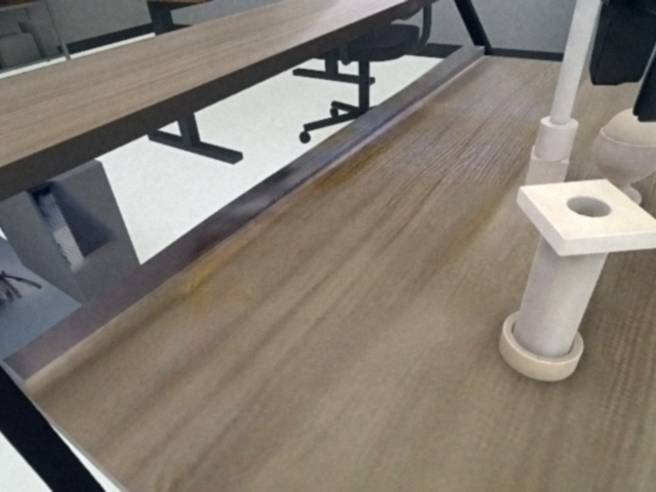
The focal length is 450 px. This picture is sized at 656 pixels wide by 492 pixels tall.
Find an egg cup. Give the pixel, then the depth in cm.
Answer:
(615, 154), 35.5 cm

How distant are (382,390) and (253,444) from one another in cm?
7.5

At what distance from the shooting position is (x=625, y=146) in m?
0.349

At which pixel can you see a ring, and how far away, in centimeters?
(523, 359), 24.9 centimeters

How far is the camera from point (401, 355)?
26.9cm

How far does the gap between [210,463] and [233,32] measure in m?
0.350

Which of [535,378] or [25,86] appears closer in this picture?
[535,378]

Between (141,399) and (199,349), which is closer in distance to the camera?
(141,399)

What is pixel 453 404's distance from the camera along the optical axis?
0.792ft

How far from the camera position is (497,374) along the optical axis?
0.255 m

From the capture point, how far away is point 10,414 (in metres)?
0.248

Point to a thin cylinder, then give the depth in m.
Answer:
[581,23], 0.336 m

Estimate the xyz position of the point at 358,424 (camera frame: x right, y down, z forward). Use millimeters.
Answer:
(16, 93, 234)

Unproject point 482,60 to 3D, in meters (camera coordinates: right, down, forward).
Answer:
(0.254, -0.305, 0.754)

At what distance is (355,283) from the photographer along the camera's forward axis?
323mm

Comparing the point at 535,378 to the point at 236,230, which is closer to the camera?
the point at 535,378

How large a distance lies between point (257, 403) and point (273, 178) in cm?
25.5

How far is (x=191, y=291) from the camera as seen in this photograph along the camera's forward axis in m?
0.324

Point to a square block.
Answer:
(639, 229)

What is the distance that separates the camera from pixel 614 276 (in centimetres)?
31.6

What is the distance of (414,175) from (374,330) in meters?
0.210

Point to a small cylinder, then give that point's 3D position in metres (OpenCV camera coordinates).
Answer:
[544, 148], at (0.184, -0.083, 0.389)
